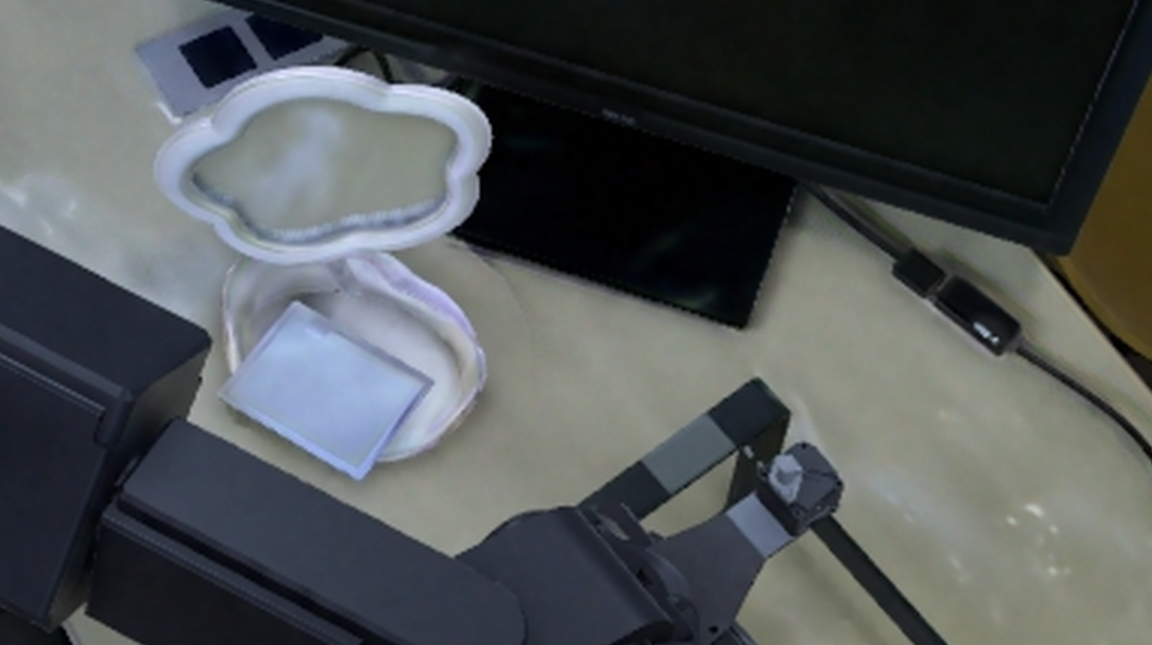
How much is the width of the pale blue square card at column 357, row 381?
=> Approximately 0.3 ft
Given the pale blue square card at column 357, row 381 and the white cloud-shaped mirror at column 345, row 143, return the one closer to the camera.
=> The white cloud-shaped mirror
